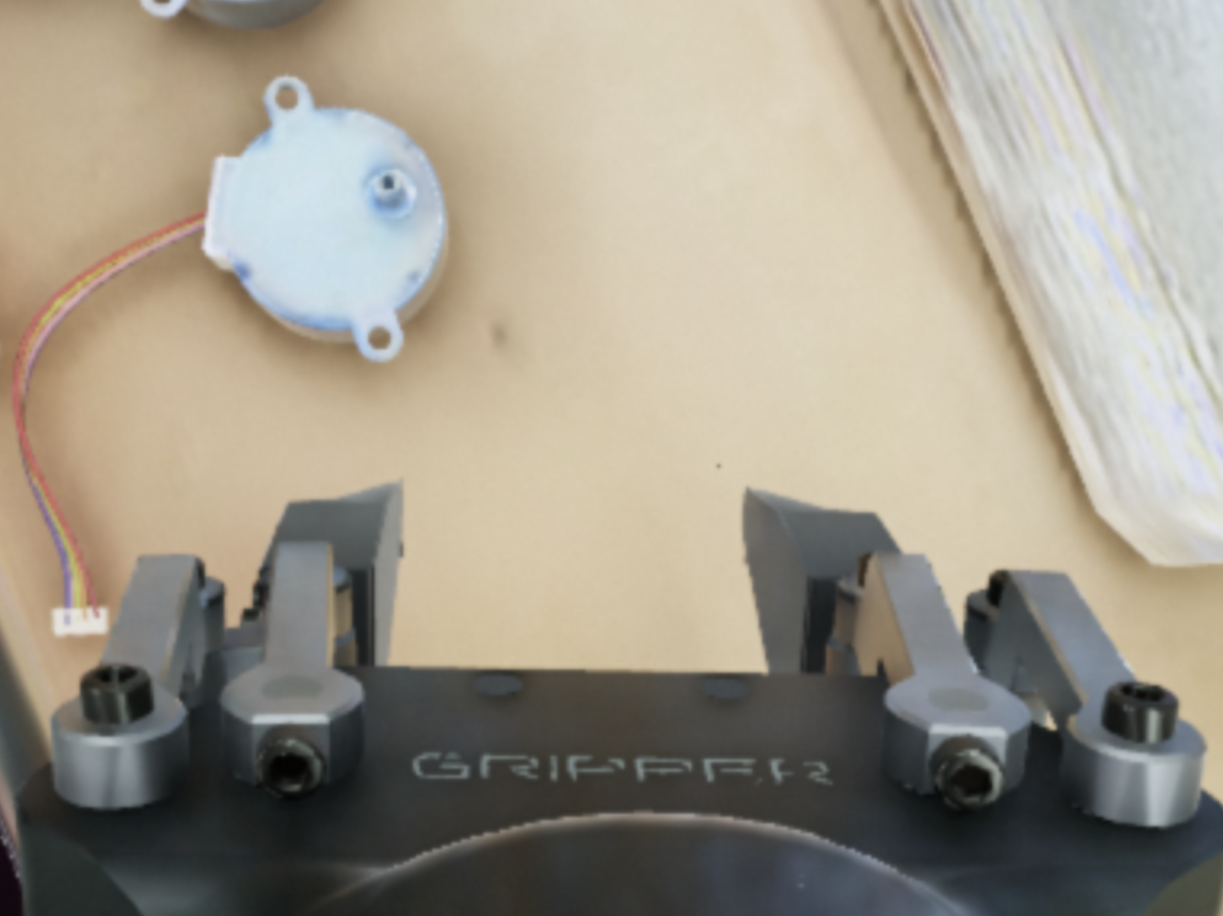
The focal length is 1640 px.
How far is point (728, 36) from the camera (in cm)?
29.1
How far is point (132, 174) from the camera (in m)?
0.290
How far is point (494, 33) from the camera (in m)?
0.291
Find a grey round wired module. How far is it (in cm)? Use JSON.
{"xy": [328, 222], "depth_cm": 27.3}
